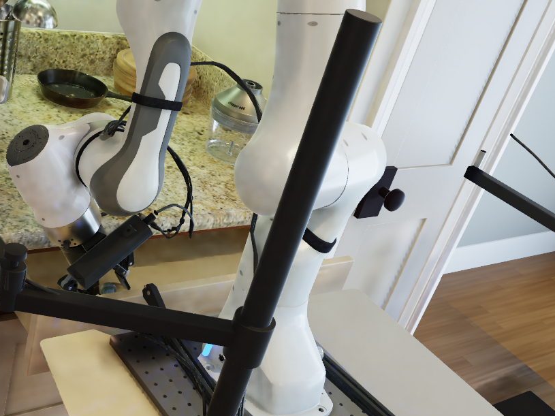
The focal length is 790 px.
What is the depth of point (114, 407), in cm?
106.9
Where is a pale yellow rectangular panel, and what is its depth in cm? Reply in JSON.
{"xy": [105, 399], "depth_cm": 107.9}
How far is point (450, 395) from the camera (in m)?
1.299
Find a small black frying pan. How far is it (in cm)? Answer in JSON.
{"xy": [52, 88], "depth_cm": 176.8}
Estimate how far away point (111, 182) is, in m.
1.048
